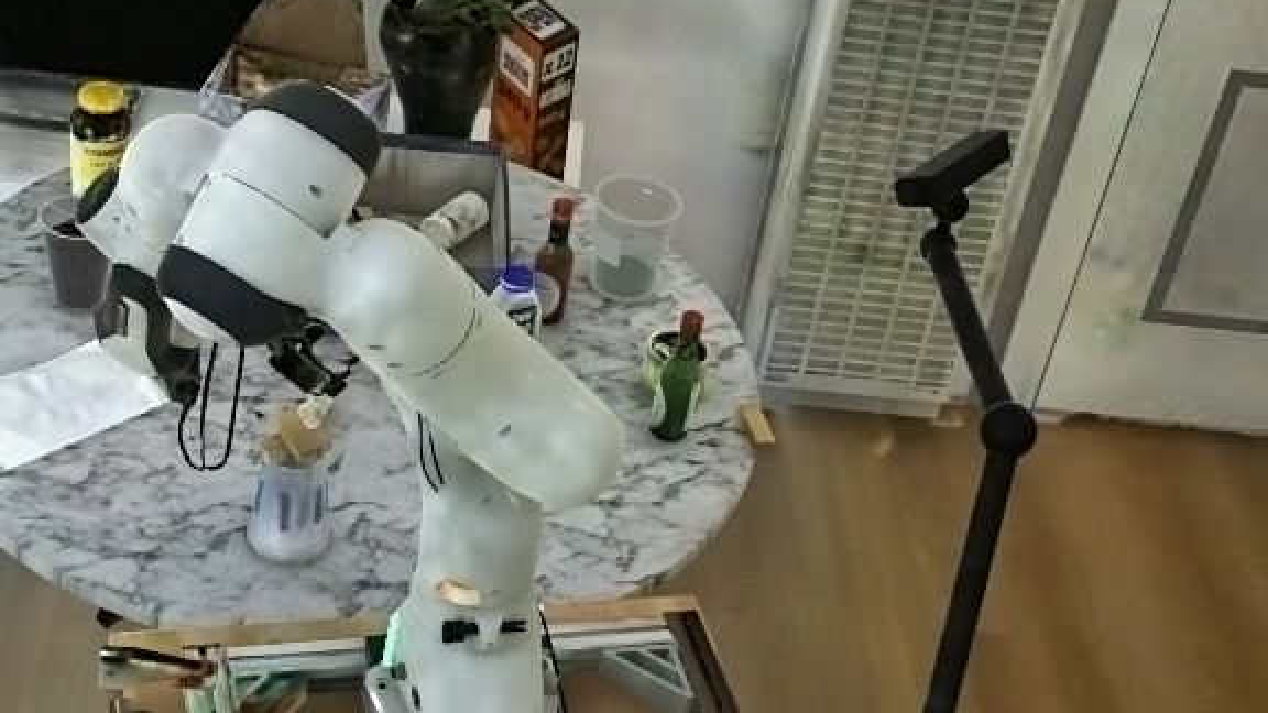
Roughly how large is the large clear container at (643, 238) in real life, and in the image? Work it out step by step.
Physical span ≈ 16.8 cm
Edge pixels: (605, 296), (646, 176)
Apparent span = √((646 - 605)² + (296 - 176)²) = 127 px
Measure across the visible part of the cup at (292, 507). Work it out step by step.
Physical span ≈ 8.0 cm
Edge pixels: (253, 510), (327, 506)
Apparent span = √((327 - 253)² + (510 - 506)²) = 74 px
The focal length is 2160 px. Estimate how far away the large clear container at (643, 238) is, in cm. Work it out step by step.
Distance = focal length × physical span / apparent span = 2160 × 16.8 / 127 = 285.7 cm
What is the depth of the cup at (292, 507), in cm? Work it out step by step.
Distance = focal length × physical span / apparent span = 2160 × 8.0 / 74 = 233.5 cm
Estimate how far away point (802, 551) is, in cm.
364.6
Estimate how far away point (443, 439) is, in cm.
190.7
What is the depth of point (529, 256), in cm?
291.0
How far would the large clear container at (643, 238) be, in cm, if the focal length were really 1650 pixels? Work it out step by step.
Distance = focal length × physical span / apparent span = 1650 × 16.8 / 127 = 218.3 cm
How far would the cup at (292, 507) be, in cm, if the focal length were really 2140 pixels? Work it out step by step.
Distance = focal length × physical span / apparent span = 2140 × 8.0 / 74 = 231.4 cm
